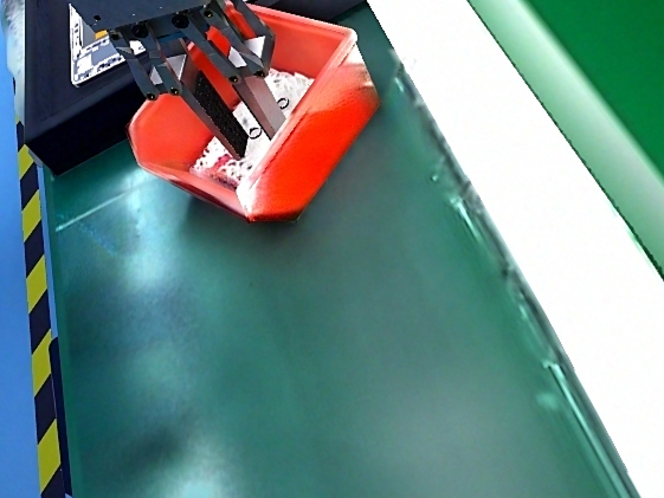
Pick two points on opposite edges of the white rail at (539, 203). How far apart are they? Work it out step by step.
Actual size ≈ 6.0 cm
Endpoints: (498, 227), (591, 175)
Apparent size = √((591 - 498)² + (227 - 175)²) = 107 px
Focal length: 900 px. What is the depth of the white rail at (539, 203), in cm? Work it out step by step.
Depth = focal length × actual size / apparent size = 900 × 6.0 / 107 = 50.5 cm
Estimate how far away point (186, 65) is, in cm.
58.1
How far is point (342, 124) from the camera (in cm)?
61.1
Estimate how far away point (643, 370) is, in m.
0.445
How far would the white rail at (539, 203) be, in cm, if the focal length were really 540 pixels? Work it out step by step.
Depth = focal length × actual size / apparent size = 540 × 6.0 / 107 = 30.3 cm
